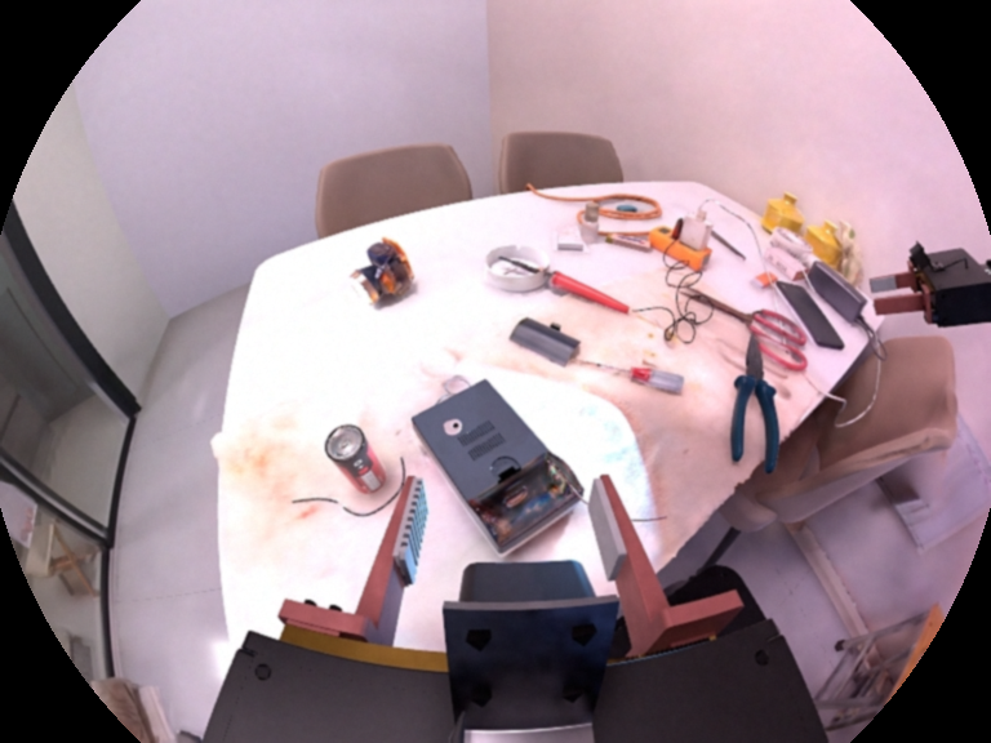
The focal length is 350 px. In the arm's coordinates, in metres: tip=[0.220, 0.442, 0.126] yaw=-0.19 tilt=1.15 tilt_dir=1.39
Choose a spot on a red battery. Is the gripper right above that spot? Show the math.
Red battery: pixel (356, 448)
Going straight down, the gripper lands at: (508, 548)
Offset right in the picture ~ -0.104 m
Offset up in the picture ~ 0.058 m
Picture right, in the arm's axes = (cos(yaw), sin(yaw)) = (cos(-0.19), sin(-0.19)) = (0.982, -0.189)
Picture up, in the arm's axes = (-sin(yaw), cos(yaw)) = (0.189, 0.982)
Move = offset right * picture right + offset up * picture up = -0.104 * (0.982, -0.189) + 0.058 * (0.189, 0.982) = (-0.091, 0.077) m
New position = tip + move = (0.220, 0.442) + (-0.091, 0.077) = (0.129, 0.519) m
Length of the move = sqrt((-0.091)**2 + 0.077**2) = 0.119 m
Lined up (within 0.02 m)? 0.119 >= 0.02, so no
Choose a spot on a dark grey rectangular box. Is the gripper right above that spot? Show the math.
Dark grey rectangular box: pixel (460, 426)
Going straight down, the gripper lands at: (508, 548)
Offset right in the picture ~ -0.035 m
Offset up in the picture ~ 0.093 m
Picture right, in the arm's axes = (cos(yaw), sin(yaw)) = (cos(-0.19), sin(-0.19)) = (0.982, -0.189)
Picture up, in the arm's axes = (-sin(yaw), cos(yaw)) = (0.189, 0.982)
Move = offset right * picture right + offset up * picture up = -0.035 * (0.982, -0.189) + 0.093 * (0.189, 0.982) = (-0.017, 0.098) m
New position = tip + move = (0.220, 0.442) + (-0.017, 0.098) = (0.203, 0.540) m
Length of the move = sqrt((-0.017)**2 + 0.098**2) = 0.099 m
Lined up (within 0.02 m)? 0.099 >= 0.02, so no
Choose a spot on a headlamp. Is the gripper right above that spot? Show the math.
Headlamp: pixel (391, 266)
Going straight down, the gripper lands at: (508, 548)
Offset right in the picture ~ -0.136 m
Offset up in the picture ~ 0.317 m
Picture right, in the arm's axes = (cos(yaw), sin(yaw)) = (cos(-0.19), sin(-0.19)) = (0.982, -0.189)
Picture up, in the arm's axes = (-sin(yaw), cos(yaw)) = (0.189, 0.982)
Move = offset right * picture right + offset up * picture up = -0.136 * (0.982, -0.189) + 0.317 * (0.189, 0.982) = (-0.074, 0.337) m
New position = tip + move = (0.220, 0.442) + (-0.074, 0.337) = (0.146, 0.779) m
Length of the move = sqrt((-0.074)**2 + 0.337**2) = 0.345 m
Lined up (within 0.02 m)? 0.345 >= 0.02, so no
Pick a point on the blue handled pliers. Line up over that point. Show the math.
Blue handled pliers: pixel (754, 378)
Going straight down, the gripper lands at: (508, 548)
Offset right in the picture ~ 0.271 m
Offset up in the picture ~ 0.147 m
Picture right, in the arm's axes = (cos(yaw), sin(yaw)) = (cos(-0.19), sin(-0.19)) = (0.982, -0.189)
Picture up, in the arm's axes = (-sin(yaw), cos(yaw)) = (0.189, 0.982)
Move = offset right * picture right + offset up * picture up = 0.271 * (0.982, -0.189) + 0.147 * (0.189, 0.982) = (0.294, 0.093) m
New position = tip + move = (0.220, 0.442) + (0.294, 0.093) = (0.514, 0.535) m
Length of the move = sqrt(0.294**2 + 0.093**2) = 0.308 m
Lined up before moving (within 0.02 m)? 0.308 >= 0.02, so no
